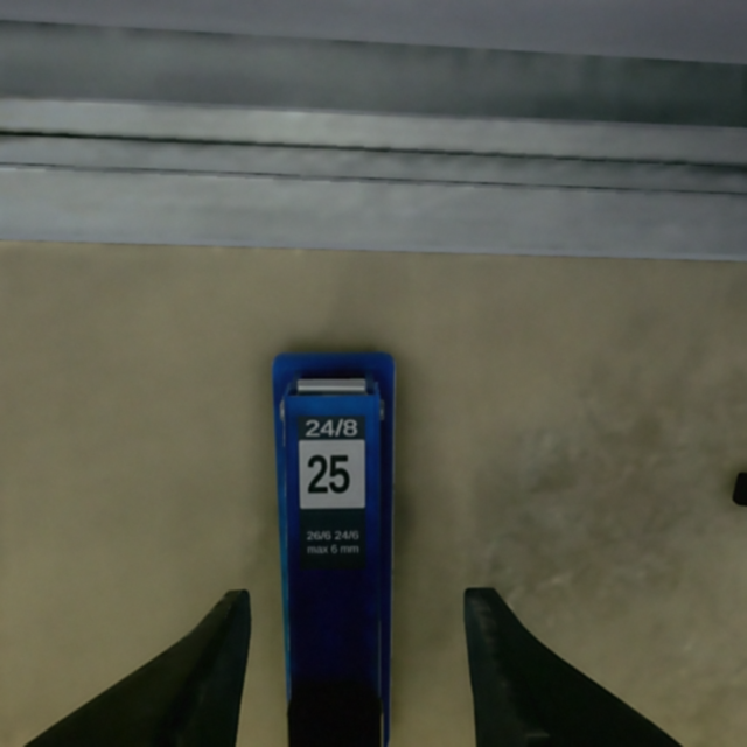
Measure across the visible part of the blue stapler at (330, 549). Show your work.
Actual size ~ 3.5 cm
Opposite edges: (279, 549), (393, 549)
Size in the image = 393 - 279 = 114 px
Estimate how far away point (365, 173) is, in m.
0.214
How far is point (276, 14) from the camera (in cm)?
18.9
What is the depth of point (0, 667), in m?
0.235
